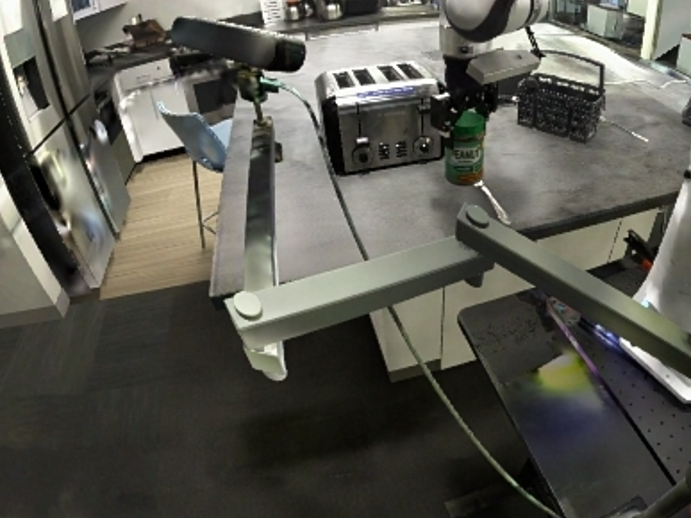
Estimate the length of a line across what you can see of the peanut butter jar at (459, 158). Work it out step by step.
Real size ≈ 7.1 cm
Edges: (444, 158), (483, 158)
Size in pixels = 483 − 444 = 39 px
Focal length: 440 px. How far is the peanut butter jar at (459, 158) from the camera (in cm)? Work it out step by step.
Depth = focal length × real size / size in pixels = 440 × 7.1 / 39 = 80.1 cm
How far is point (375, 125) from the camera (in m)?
0.923
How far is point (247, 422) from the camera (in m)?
1.440
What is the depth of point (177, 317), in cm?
186.7
